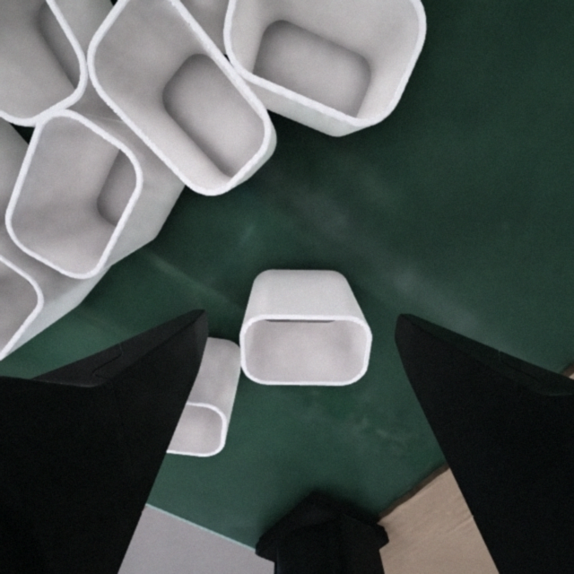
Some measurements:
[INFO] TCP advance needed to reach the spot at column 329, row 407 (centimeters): 3.1
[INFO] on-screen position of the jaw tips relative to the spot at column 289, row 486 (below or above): above
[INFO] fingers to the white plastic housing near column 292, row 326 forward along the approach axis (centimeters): 2.4
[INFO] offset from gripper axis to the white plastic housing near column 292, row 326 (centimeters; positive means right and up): (-0.3, -1.4)
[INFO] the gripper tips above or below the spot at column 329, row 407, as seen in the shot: above
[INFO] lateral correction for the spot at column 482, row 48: right
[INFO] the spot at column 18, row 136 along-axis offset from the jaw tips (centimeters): 2.6
